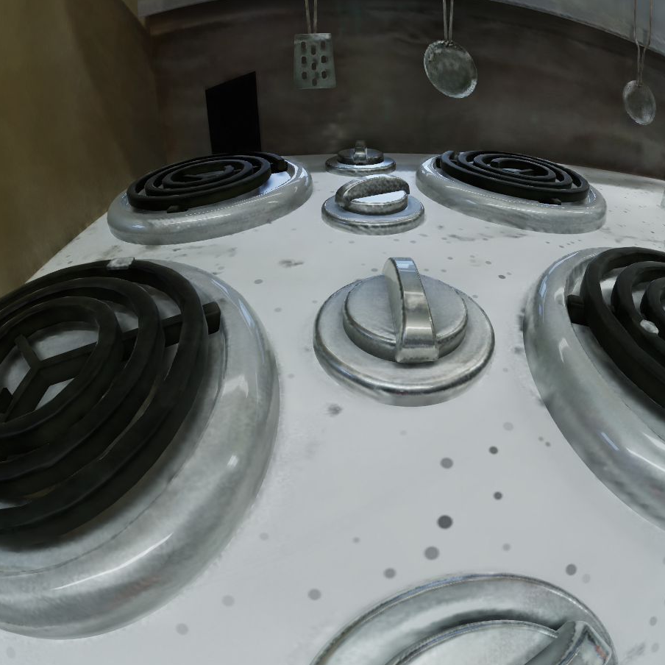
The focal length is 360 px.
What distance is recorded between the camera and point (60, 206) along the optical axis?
0.521 ft

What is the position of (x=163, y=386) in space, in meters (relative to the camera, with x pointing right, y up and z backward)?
(-0.034, -0.012, -0.068)

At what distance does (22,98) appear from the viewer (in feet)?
0.350

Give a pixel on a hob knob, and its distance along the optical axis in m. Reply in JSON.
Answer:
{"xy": [404, 329], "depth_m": 0.082}

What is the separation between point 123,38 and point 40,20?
0.097m

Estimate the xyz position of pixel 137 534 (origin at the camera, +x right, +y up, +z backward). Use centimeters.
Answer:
(-3.2, -3.5, -4.9)

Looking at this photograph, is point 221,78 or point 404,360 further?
point 221,78

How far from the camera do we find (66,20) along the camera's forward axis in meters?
0.113

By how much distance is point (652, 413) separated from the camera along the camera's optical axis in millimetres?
65

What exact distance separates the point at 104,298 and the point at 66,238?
114 mm

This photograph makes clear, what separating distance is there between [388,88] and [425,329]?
26.5 cm

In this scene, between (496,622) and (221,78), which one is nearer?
(496,622)

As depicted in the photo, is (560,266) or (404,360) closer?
(404,360)

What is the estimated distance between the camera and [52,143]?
0.460ft

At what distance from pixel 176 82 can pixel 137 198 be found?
0.544 ft

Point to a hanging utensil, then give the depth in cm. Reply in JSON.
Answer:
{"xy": [453, 68], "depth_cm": 19.5}

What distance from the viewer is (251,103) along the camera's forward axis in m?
0.258

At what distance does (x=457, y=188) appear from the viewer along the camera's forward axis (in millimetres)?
176

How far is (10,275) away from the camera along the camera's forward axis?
0.127 m
